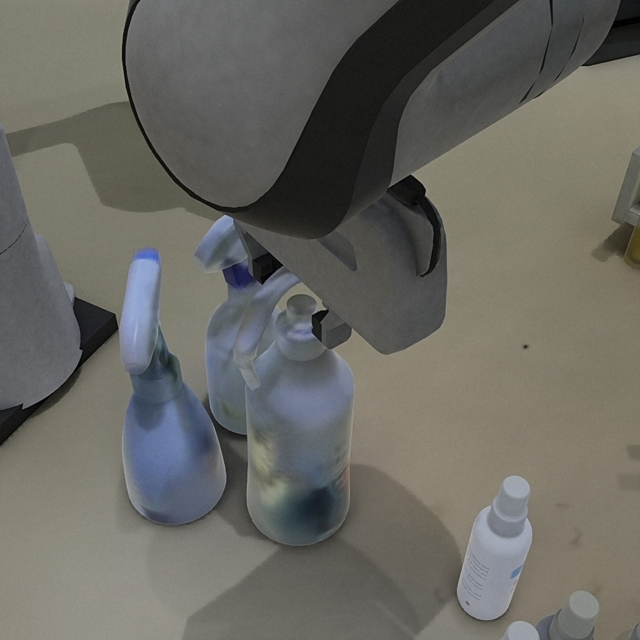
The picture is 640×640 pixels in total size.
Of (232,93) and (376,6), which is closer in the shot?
(376,6)

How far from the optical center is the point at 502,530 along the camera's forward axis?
51.7cm

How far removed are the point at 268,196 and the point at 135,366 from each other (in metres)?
0.31

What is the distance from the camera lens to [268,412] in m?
0.53

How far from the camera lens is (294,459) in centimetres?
54.9

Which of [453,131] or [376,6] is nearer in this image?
[376,6]

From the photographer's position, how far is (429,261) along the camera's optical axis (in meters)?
0.37

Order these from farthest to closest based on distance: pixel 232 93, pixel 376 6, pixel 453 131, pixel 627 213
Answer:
1. pixel 627 213
2. pixel 453 131
3. pixel 232 93
4. pixel 376 6

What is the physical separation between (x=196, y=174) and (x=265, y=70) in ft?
0.15

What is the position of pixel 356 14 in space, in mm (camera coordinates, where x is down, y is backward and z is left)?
(-69, -193, -8)

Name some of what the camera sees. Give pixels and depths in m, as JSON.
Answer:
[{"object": "translucent spray bottle", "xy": [305, 399], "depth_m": 0.523}, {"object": "small white spray bottle", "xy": [486, 583], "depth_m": 0.548}, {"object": "blue spray bottle", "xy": [170, 492], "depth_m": 0.604}]

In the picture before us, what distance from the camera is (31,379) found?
0.68 meters

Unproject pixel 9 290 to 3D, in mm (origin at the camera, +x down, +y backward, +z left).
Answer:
(-22, -635, 232)

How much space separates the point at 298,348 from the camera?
50.6 centimetres

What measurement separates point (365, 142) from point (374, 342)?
198 mm

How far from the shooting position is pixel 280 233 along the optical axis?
0.27 metres

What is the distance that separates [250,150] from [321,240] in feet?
0.60

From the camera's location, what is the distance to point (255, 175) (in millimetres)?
234
